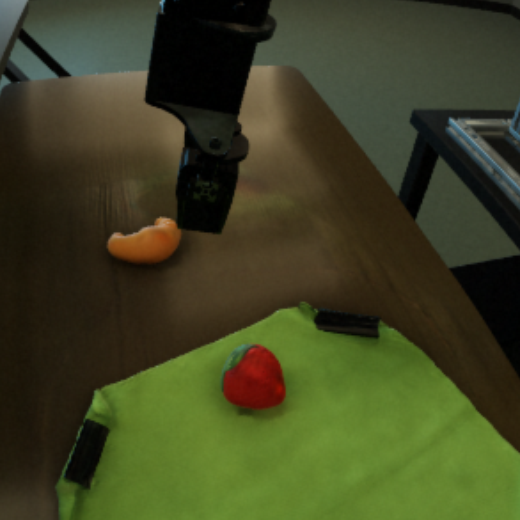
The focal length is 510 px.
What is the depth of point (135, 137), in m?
0.568
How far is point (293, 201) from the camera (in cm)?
50.1
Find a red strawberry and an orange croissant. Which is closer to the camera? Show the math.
Red strawberry: pixel (245, 370), depth ≈ 30.6 cm
Orange croissant: pixel (164, 238), depth ≈ 41.3 cm
Comparison: 30.6 < 41.3
Closer to the camera: red strawberry
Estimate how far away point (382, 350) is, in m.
0.368
